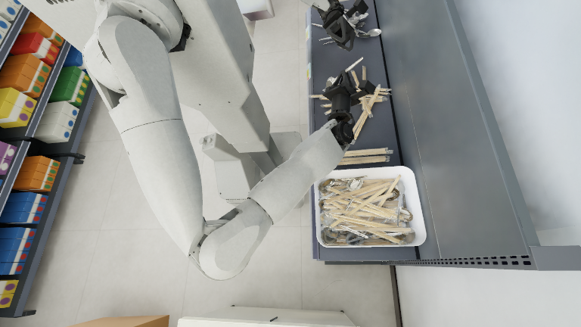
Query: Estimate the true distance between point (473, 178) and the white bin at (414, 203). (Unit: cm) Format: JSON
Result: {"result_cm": 33.0}
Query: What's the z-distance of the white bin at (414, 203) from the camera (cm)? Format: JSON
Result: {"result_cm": 76.0}
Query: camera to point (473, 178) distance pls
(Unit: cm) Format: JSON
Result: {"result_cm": 44.8}
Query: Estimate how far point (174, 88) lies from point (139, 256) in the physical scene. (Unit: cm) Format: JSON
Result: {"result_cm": 180.5}
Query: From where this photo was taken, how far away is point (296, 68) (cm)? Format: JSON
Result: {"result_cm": 220.4}
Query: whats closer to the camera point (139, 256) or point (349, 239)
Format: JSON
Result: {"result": "point (349, 239)"}
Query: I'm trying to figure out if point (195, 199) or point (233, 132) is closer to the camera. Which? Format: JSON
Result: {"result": "point (195, 199)"}
